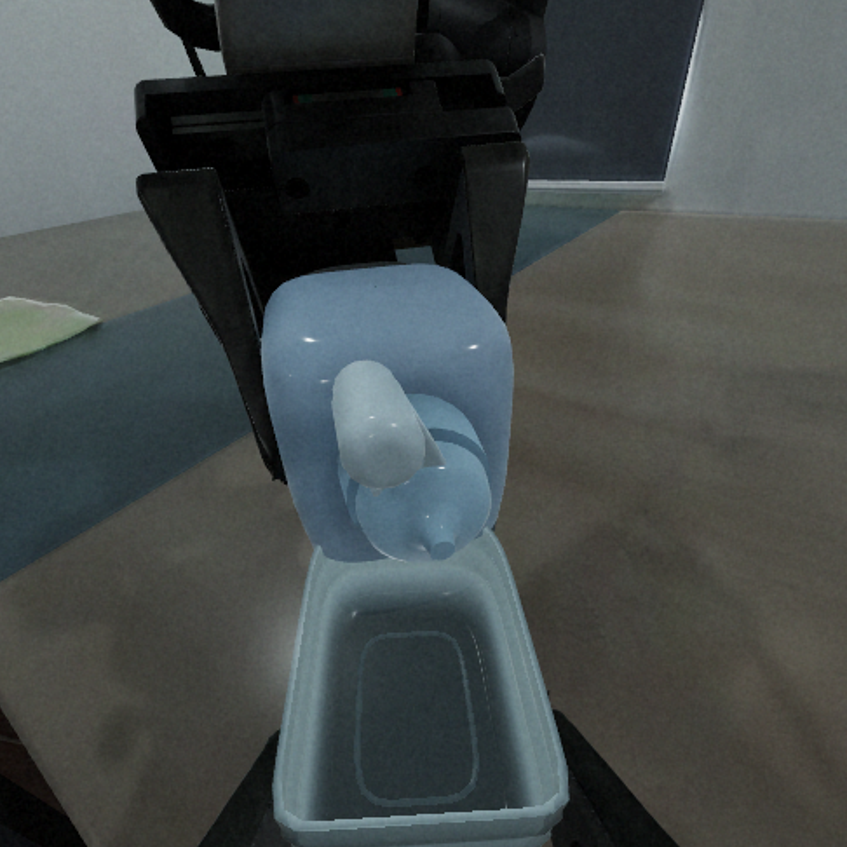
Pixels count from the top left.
> need width of the light blue container at (426, 393)
Spell it out.
Fifty-one millimetres
